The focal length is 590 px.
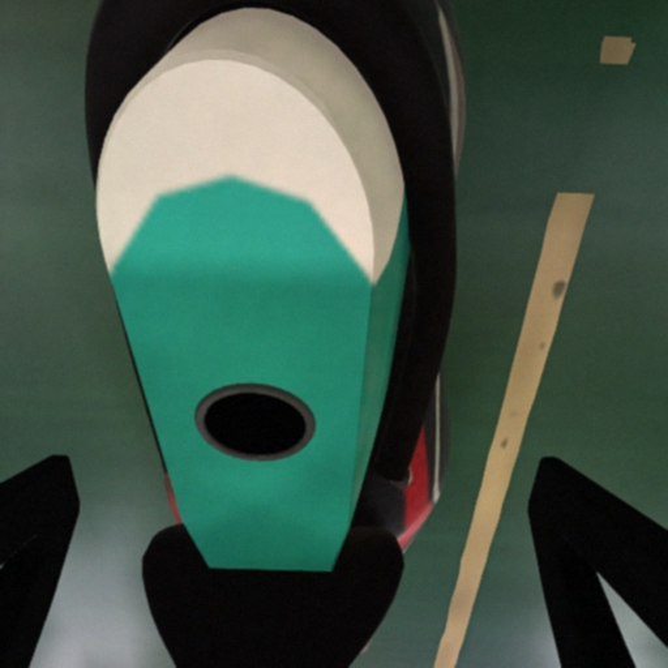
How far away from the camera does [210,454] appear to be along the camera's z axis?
0.232ft

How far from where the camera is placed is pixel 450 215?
3.20 inches

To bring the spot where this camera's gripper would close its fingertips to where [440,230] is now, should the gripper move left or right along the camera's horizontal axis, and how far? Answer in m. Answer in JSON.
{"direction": "right", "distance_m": 0.020}

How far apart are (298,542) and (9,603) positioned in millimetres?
51

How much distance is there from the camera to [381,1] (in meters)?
0.053

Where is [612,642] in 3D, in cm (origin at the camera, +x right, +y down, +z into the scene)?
(4.4, 4.9, 9.4)

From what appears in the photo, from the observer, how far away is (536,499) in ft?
0.368

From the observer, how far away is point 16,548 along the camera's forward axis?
93mm

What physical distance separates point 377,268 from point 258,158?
0.57 inches

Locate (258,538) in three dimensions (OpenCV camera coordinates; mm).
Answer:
(-11, 29, 84)

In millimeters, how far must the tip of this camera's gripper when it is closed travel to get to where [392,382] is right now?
26

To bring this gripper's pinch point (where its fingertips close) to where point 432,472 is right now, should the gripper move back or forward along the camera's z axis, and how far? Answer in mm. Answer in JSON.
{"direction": "forward", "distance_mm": 30}

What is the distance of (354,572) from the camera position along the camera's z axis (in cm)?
9.3

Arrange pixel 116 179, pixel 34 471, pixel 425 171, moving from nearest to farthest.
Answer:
pixel 116 179 < pixel 425 171 < pixel 34 471

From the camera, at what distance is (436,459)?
0.146 metres

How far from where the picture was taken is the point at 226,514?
3.16 inches

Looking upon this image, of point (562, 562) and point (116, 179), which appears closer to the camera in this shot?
point (116, 179)

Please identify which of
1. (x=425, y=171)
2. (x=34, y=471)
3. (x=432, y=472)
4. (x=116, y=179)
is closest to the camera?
(x=116, y=179)

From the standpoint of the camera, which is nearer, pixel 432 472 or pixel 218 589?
pixel 218 589

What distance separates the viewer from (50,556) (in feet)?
0.342

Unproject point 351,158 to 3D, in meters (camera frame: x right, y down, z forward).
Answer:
(0.001, -0.013, 0.044)

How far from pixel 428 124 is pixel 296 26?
0.018 metres

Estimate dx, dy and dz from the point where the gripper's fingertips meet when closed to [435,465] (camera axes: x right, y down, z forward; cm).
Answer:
(3.1, 0.4, 3.1)

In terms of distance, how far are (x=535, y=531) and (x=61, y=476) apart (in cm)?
8.9

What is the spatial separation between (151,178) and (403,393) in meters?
0.075

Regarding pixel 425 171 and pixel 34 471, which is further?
pixel 34 471

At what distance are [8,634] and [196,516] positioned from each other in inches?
1.66
